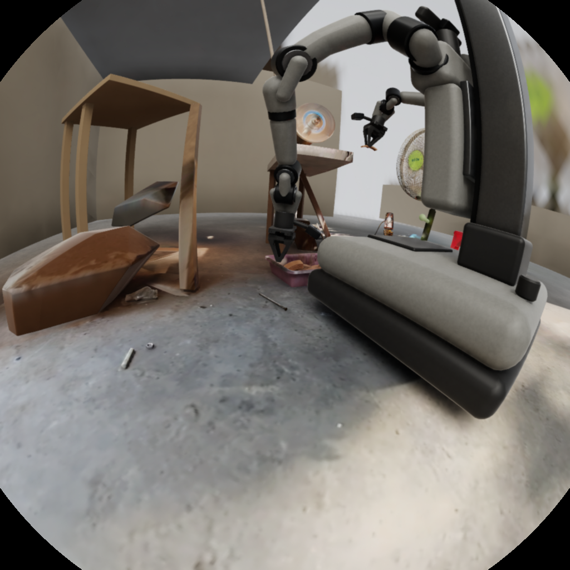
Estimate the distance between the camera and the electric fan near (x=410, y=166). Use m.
Close to 1.124m.

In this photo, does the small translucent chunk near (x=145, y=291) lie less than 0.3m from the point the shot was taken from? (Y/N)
N.

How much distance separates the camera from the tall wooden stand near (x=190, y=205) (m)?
0.726m.

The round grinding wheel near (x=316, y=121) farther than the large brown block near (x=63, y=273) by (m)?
The round grinding wheel near (x=316, y=121) sits 0.480m further back.

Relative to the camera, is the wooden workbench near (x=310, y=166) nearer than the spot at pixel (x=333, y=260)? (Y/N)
N.

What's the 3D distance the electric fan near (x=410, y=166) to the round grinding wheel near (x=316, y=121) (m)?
0.640m or so.

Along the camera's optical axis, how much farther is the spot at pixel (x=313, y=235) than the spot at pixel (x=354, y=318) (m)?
Roughly 0.220m farther from the camera.

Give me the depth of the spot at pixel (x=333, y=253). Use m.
The camera is 0.488m from the spot at pixel (x=333, y=253).

